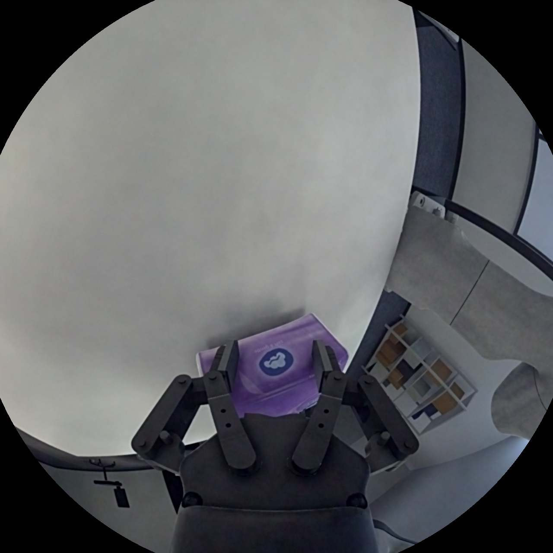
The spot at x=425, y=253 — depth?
21.6 centimetres.
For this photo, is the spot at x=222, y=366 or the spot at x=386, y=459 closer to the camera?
The spot at x=386, y=459.
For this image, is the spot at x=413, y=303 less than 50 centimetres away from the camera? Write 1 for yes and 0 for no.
1
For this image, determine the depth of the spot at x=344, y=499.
4.3 centimetres.
